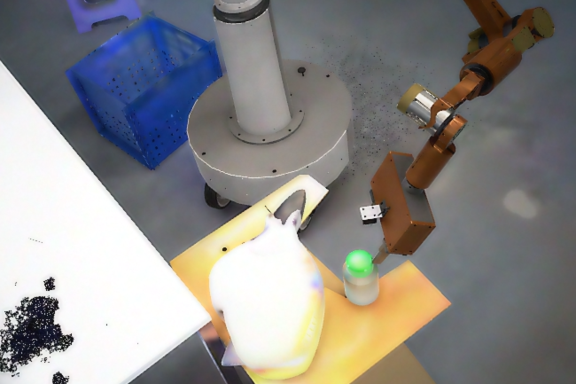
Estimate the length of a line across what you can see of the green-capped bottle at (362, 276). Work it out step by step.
Physical size ≈ 6.5 cm
Endpoints: (344, 278), (378, 276)
Apparent size = √((378 − 344)² + (278 − 276)²) = 34 px
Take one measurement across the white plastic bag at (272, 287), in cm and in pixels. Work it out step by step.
Physical size ≈ 21.4 cm
Endpoints: (211, 297), (322, 279)
Apparent size = √((322 − 211)² + (297 − 279)²) = 112 px
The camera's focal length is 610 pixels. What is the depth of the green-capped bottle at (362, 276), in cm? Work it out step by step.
Distance from the camera = focal length × physical size ÷ apparent size = 610 × 6.5 ÷ 34 = 116.6 cm
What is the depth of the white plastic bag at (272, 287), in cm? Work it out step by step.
Distance from the camera = focal length × physical size ÷ apparent size = 610 × 21.4 ÷ 112 = 116.6 cm
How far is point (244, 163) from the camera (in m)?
1.861
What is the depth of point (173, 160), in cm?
240.6
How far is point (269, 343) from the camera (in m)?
1.082
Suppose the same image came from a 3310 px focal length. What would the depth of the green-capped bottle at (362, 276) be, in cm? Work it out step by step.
Distance from the camera = focal length × physical size ÷ apparent size = 3310 × 6.5 ÷ 34 = 632.8 cm
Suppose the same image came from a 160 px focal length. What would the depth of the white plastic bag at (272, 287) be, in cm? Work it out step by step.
Distance from the camera = focal length × physical size ÷ apparent size = 160 × 21.4 ÷ 112 = 30.6 cm
